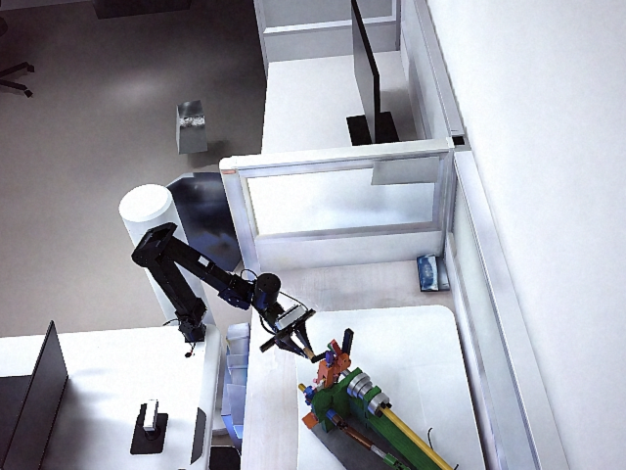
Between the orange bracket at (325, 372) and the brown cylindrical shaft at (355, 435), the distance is sixteen centimetres.
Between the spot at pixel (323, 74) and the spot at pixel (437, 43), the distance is eighty-four centimetres.
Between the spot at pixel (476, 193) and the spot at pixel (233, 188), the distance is sixty-five centimetres.
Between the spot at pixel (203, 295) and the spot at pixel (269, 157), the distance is fifty-nine centimetres.
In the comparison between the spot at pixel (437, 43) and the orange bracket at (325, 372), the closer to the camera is the orange bracket at (325, 372).
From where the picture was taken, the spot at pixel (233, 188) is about one hundred sixty-five centimetres away.
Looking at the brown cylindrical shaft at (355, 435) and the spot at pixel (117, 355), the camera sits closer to the brown cylindrical shaft at (355, 435).
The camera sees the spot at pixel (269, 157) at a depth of one hundred sixty-two centimetres.
